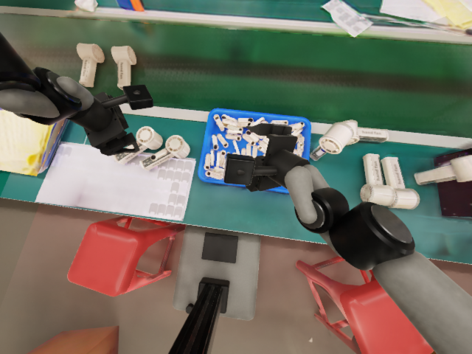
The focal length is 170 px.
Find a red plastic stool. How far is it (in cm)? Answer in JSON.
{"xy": [99, 248], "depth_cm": 77.1}
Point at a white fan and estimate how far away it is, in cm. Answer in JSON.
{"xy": [343, 133], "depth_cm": 41.3}
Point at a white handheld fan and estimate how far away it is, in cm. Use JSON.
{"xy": [144, 140], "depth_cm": 53.4}
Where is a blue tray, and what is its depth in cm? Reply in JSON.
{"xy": [212, 125], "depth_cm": 58.0}
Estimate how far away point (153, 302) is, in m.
1.136
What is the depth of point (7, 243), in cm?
125.1
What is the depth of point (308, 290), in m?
1.120
